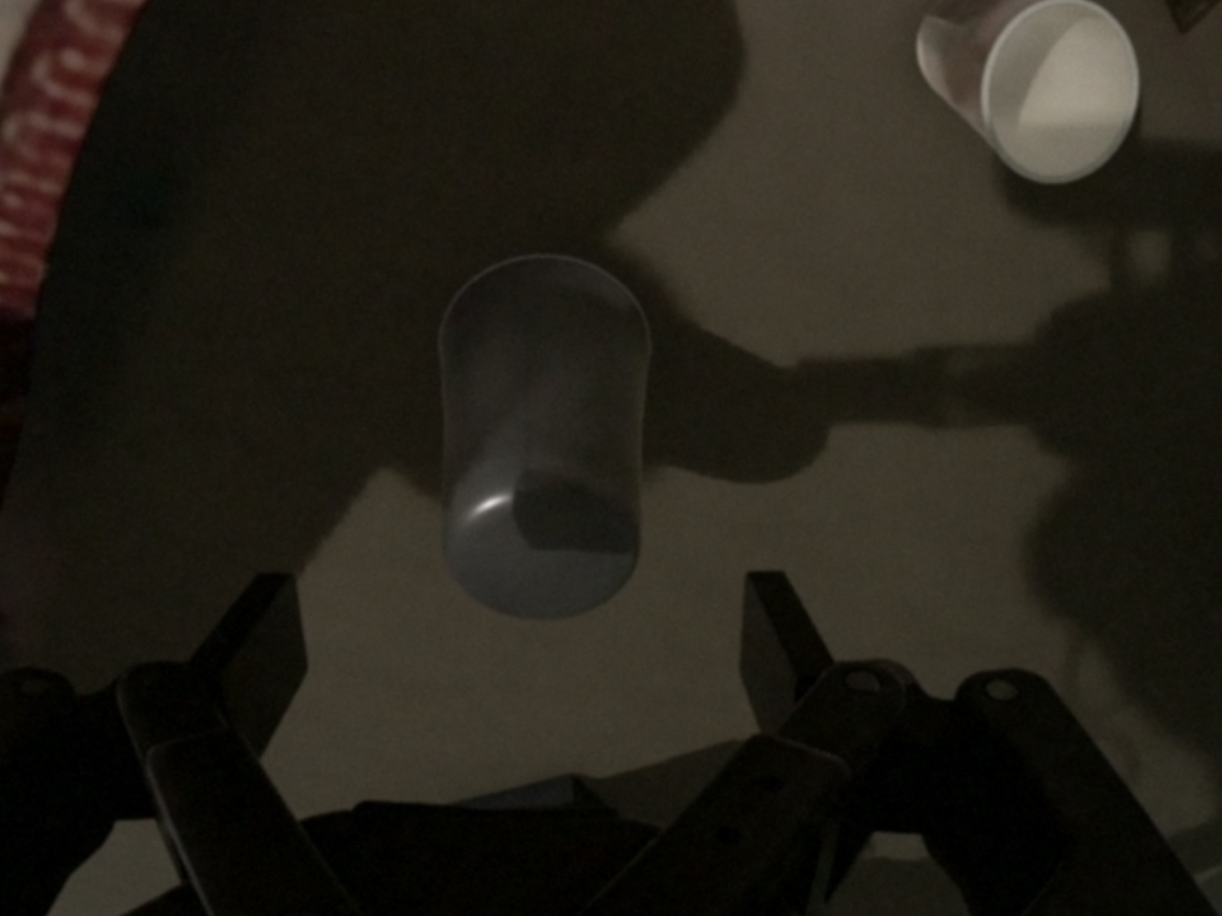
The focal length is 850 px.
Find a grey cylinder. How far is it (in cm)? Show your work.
Location: (528, 413)
Opposite edges: (444, 438), (641, 438)
Size in pixels = 641 − 444 = 197 px
Actual size ≈ 5.6 cm
Depth = focal length × actual size / size in pixels = 850 × 5.6 / 197 = 24.2 cm
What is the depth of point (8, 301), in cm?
13.4
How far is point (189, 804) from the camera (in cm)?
7.2
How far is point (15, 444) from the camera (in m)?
0.172
